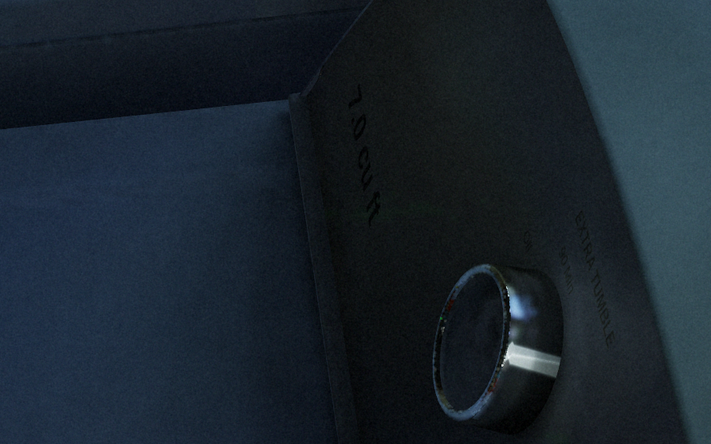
1. Of the spot at pixel column 445, row 217 and the spot at pixel column 646, row 351, which has the smaller depth?
The spot at pixel column 646, row 351 is in front.
2. Judging from the image, how far is the spot at pixel column 628, row 143 from the spot at pixel column 67, row 90? I need it in millimetres.
My estimate is 381 millimetres.
3. The spot at pixel column 667, row 72 to the spot at pixel column 445, row 217, how far? I need it in millimetres.
About 102 millimetres apart.
4. Which has the larger distance to the camera, the spot at pixel column 67, row 90 or the spot at pixel column 689, row 140?
I think the spot at pixel column 67, row 90.
5. So how far away from us is the spot at pixel column 628, row 143 in this picture? I need it in millimetres.
Around 714 millimetres.
6. Give me the range from the camera to the spot at pixel column 667, row 72. I need it in millimetres.
The depth is 737 millimetres.
7. What's the depth of the spot at pixel column 501, row 391 in this frame? I need it in millimetres.
Its depth is about 712 millimetres.
